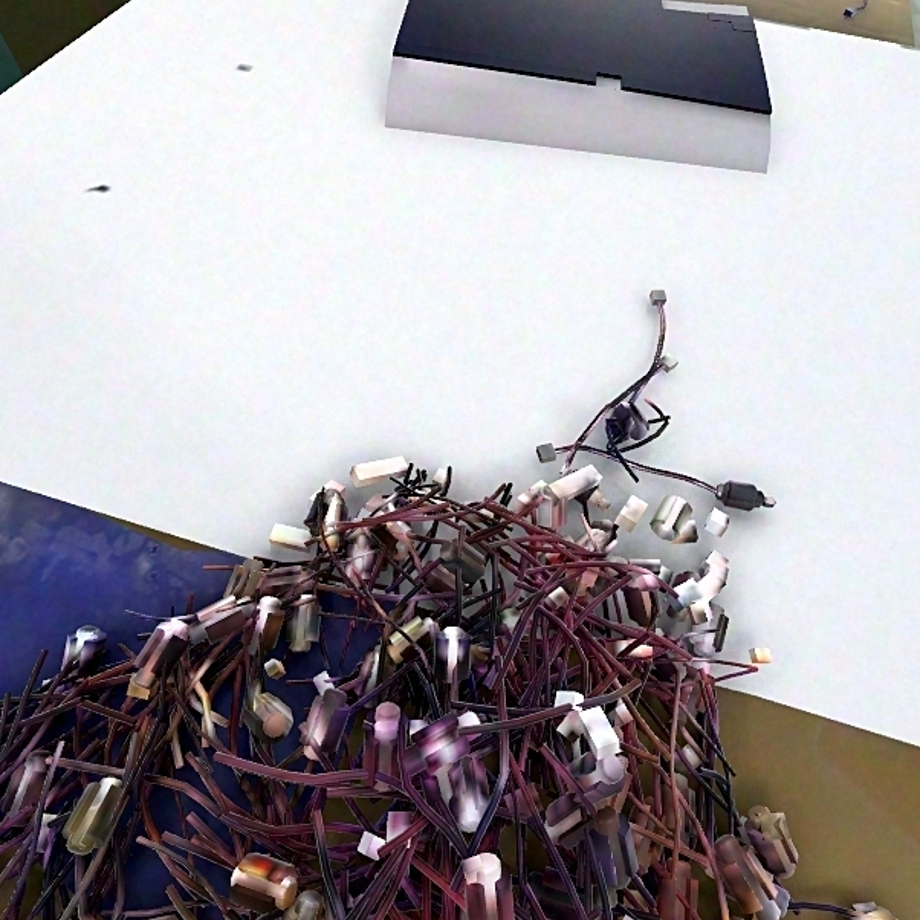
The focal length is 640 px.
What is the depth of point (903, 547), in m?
0.16
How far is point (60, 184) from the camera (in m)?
0.22
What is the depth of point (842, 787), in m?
0.13
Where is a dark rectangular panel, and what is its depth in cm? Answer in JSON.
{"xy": [553, 81], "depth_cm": 24.5}
